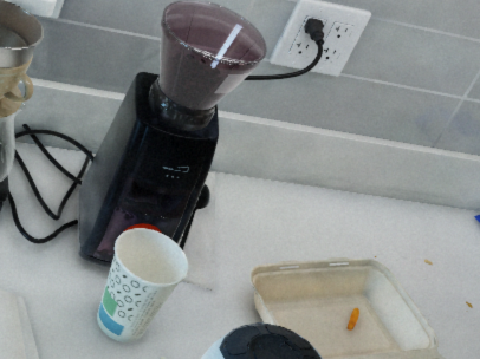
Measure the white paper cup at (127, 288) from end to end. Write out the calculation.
True size ≈ 13.4 cm
Edge pixels: (99, 326), (167, 236)
Apparent size = √((167 − 99)² + (326 − 236)²) = 113 px
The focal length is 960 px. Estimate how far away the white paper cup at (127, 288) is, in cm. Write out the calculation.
Depth = focal length × true size / apparent size = 960 × 13.4 / 113 = 113.8 cm
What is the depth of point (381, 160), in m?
1.532
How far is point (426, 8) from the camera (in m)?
1.392
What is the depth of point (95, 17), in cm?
130.4
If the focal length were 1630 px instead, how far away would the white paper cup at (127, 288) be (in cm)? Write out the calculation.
Depth = focal length × true size / apparent size = 1630 × 13.4 / 113 = 193.3 cm
